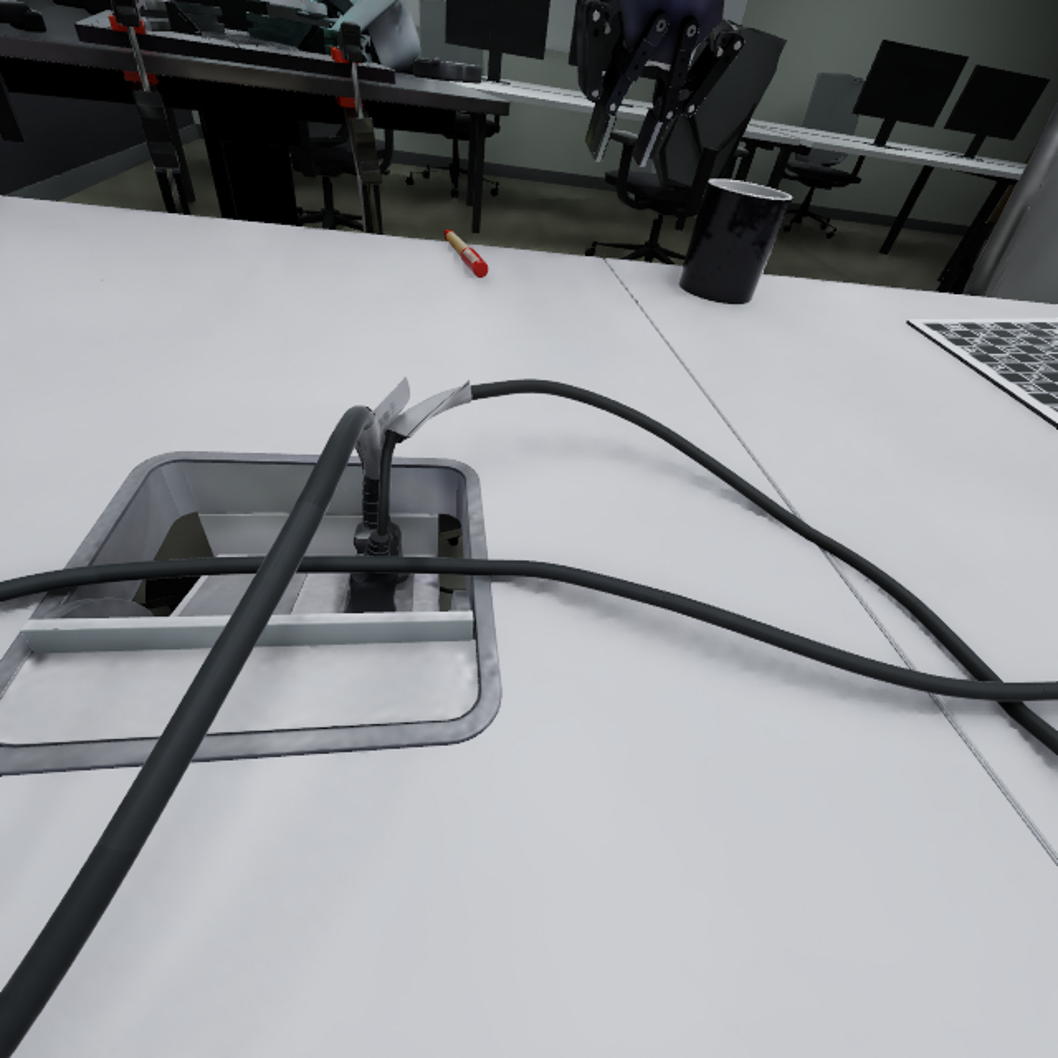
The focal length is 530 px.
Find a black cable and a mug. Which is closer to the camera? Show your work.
Black cable: at (941, 633), depth ≈ 23.0 cm
Mug: at (754, 214), depth ≈ 49.7 cm
Compare the depths: 23.0 < 49.7
Closer: black cable
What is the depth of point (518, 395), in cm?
35.0
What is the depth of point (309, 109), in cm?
62.9
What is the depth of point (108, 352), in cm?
32.4
